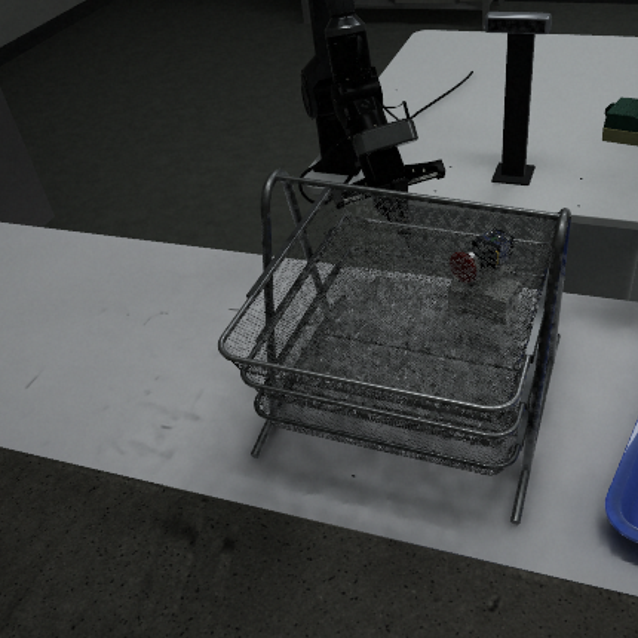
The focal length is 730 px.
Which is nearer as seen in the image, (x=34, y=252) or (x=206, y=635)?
(x=206, y=635)

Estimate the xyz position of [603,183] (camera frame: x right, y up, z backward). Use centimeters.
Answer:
(43.9, 21.0, -110.5)

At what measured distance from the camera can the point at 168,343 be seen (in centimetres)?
93.8

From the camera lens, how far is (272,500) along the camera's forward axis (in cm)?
73.1

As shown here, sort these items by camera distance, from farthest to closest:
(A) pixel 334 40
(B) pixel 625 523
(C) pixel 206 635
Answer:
(A) pixel 334 40 > (B) pixel 625 523 > (C) pixel 206 635

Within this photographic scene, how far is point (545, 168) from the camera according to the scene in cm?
115.8

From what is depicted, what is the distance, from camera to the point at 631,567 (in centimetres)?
62.6

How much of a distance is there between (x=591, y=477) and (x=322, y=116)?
0.71 metres

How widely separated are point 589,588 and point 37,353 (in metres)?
0.72

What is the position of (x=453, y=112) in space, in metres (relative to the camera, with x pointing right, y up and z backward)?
(0.251, 0.386, -1.350)

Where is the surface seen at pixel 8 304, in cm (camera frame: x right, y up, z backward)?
(-43.4, 2.0, -104.5)

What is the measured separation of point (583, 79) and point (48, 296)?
1.05m

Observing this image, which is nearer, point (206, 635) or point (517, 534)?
point (206, 635)

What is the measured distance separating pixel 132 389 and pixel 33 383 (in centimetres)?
13.1

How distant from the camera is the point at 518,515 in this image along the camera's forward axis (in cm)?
66.9

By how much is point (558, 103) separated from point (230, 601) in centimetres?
111.3

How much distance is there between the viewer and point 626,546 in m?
0.64

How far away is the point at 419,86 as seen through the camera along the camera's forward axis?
4.765 ft

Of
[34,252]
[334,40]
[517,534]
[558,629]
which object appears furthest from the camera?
[34,252]

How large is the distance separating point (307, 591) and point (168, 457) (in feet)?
0.96

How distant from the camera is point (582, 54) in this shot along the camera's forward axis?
4.876 feet

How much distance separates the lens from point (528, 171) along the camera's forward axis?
114.7 centimetres
